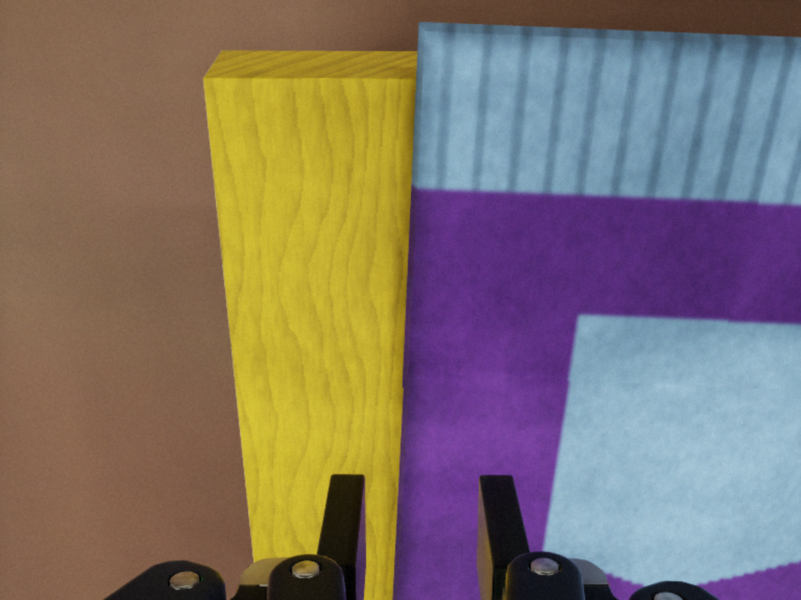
Tell me the sideways distance I'd have to cover to line up with pixel (517, 65). I need it in centimeters. Answer in a sentence.
With respect to the gripper tips, the lateral displacement of pixel (517, 65) is 1.9 cm right.
to reach pixel (144, 368) do the jaws go right?
no
Tell me the gap between the fingertips and pixel (787, 571). I need it in centimeters. Answer in a sentence.
The distance separating pixel (787, 571) from the fingertips is 10.9 cm.
Before grasping, in my camera's picture, do I need to go up or down to point straight at pixel (517, 65)? Answer in a sentence.
For the fingers to point right at pixel (517, 65), the wrist-cam view says move up.
How far in the gripper's pointing direction does pixel (517, 65) lie beyond the fingertips? I need it in centimeters. Answer in a sentence.
Along the gripper's pointing direction, pixel (517, 65) lies ahead of the fingertips by 0.5 cm.
